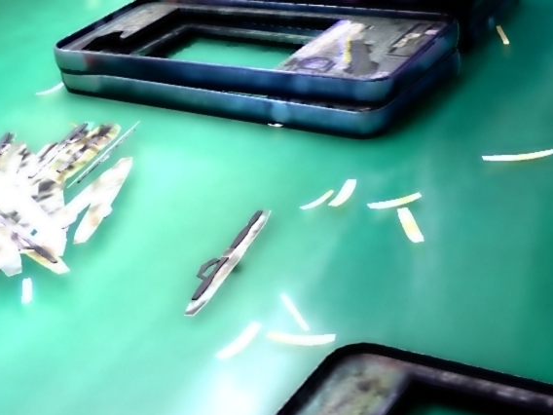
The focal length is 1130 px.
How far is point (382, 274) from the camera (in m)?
0.349
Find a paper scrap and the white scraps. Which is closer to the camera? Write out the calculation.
Paper scrap: pixel (411, 232), depth ≈ 36.6 cm
White scraps: pixel (273, 335), depth ≈ 32.3 cm
Comparison: 32.3 < 36.6
Closer: white scraps
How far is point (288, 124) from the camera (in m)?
0.449
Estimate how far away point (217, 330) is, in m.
0.332
